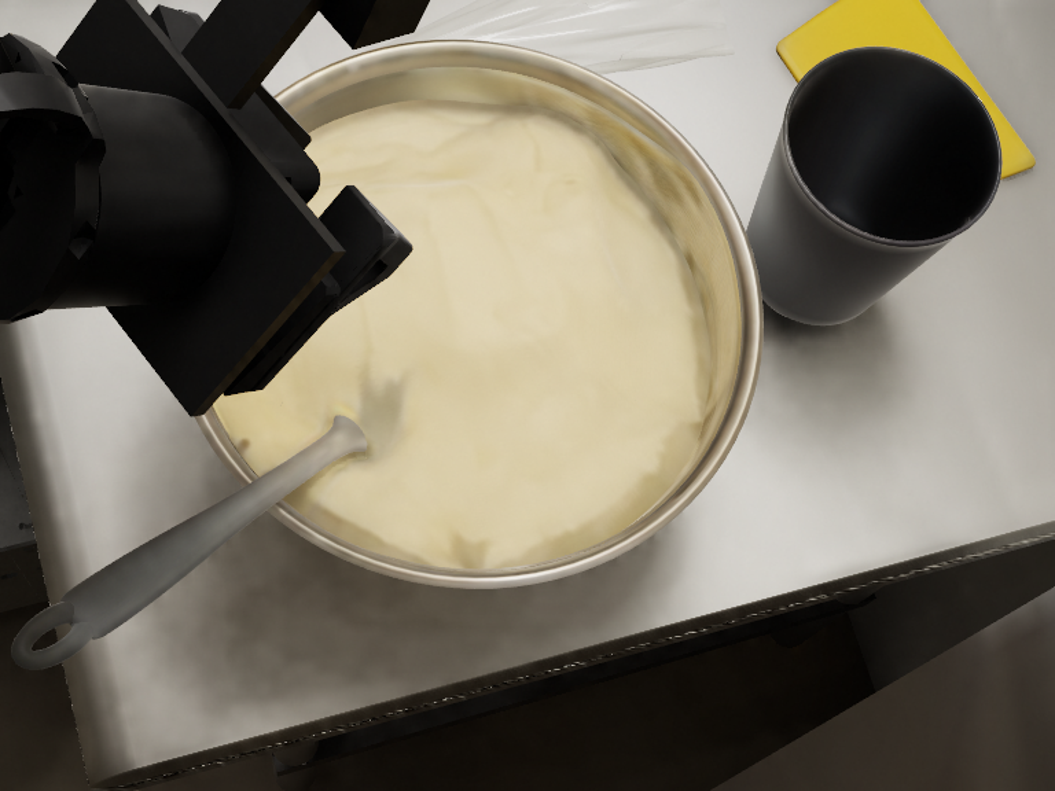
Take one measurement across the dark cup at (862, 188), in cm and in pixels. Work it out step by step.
Real size: about 9.1 cm
Edges: (790, 96), (922, 263)
Size in the image = sqrt((922 - 790)^2 + (263 - 96)^2) = 213 px
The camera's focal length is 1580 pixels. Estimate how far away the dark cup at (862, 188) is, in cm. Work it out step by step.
Depth = focal length * real size / size in the image = 1580 * 9.1 / 213 = 67.5 cm
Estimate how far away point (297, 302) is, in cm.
41.8
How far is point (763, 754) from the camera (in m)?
1.558
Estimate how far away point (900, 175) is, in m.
0.745
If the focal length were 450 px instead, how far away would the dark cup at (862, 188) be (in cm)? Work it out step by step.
Depth = focal length * real size / size in the image = 450 * 9.1 / 213 = 19.2 cm
